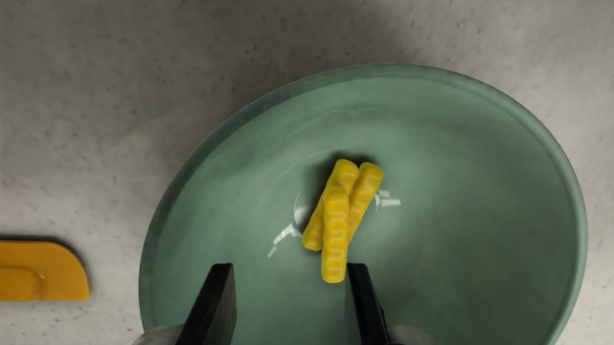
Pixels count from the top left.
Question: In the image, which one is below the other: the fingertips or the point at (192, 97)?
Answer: the fingertips

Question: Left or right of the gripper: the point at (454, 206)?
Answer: right

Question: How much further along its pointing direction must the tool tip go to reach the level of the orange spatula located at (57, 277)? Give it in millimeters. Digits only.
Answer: 76

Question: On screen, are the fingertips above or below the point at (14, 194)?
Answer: below

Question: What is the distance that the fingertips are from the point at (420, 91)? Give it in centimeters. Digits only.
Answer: 8.3

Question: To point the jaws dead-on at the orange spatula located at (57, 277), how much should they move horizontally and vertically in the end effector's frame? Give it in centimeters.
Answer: left: 13.1, down: 4.6

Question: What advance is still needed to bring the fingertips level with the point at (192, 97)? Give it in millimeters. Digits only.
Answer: 91

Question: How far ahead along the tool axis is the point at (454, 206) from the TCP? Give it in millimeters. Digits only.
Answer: 77

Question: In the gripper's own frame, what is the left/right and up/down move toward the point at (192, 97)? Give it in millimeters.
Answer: left: 53, up: 49

